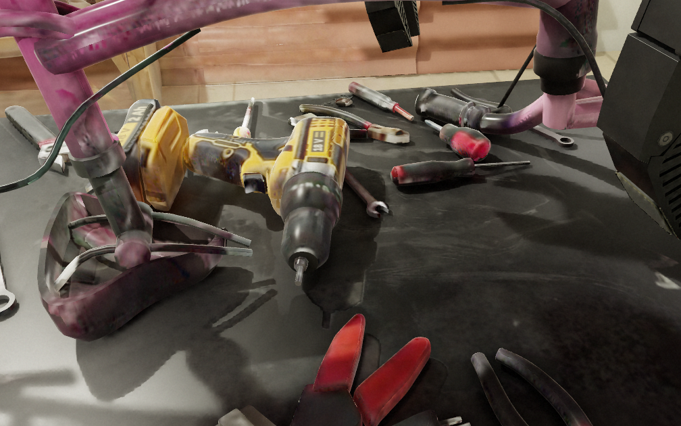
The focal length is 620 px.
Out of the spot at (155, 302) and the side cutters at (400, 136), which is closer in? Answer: spot at (155, 302)
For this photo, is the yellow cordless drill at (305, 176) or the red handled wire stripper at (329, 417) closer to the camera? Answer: red handled wire stripper
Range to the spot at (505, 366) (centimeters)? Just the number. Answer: 43.4
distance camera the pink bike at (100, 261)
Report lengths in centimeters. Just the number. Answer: 50.1
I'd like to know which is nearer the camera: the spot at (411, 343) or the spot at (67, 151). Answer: spot at (411, 343)
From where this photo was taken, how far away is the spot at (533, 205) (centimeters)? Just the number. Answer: 59.0
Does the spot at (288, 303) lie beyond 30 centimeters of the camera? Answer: yes
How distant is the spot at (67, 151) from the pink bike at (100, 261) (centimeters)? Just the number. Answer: 23.1
